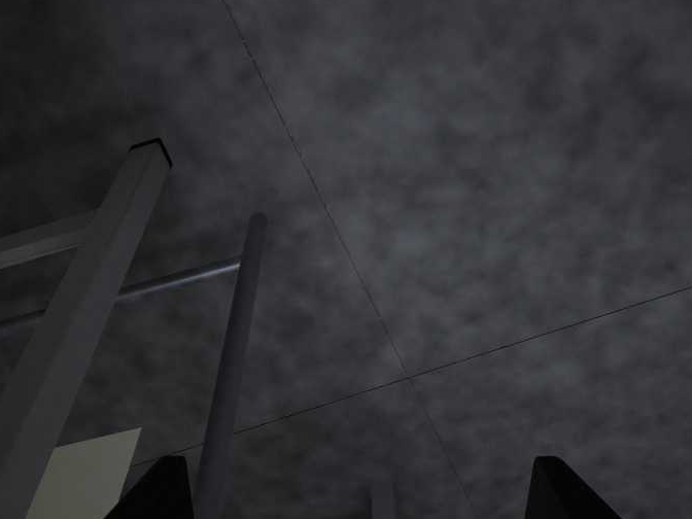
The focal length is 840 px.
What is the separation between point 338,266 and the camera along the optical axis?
1154 mm

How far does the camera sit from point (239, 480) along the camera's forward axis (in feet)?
4.509

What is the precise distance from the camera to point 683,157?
3.500 ft

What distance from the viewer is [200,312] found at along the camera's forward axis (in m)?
1.196

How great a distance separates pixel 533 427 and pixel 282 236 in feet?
1.690

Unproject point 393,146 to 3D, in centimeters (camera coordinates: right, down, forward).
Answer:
(6.1, -14.3, 106.0)

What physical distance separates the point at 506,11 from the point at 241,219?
0.426 m

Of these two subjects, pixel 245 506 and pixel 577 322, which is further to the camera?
pixel 245 506

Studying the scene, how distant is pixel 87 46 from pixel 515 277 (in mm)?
633

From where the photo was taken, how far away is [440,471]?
1.363 meters

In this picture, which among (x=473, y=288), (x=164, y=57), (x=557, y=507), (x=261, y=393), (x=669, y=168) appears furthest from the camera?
(x=261, y=393)

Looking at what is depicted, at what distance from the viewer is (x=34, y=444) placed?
61.9cm

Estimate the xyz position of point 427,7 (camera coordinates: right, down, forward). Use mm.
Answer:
(95, -291, 968)

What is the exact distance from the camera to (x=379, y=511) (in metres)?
1.329

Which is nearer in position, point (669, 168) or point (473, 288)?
point (669, 168)

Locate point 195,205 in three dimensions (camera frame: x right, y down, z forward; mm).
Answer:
(-199, -71, 1105)

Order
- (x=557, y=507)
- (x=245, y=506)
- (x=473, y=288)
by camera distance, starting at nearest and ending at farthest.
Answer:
1. (x=557, y=507)
2. (x=473, y=288)
3. (x=245, y=506)

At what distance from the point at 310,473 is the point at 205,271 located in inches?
19.14

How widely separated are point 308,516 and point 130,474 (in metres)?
0.305

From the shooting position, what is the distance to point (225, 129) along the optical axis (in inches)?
41.25

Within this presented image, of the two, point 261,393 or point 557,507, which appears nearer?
point 557,507

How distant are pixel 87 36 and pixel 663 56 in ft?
2.244

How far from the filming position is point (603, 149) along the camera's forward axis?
1.062 m
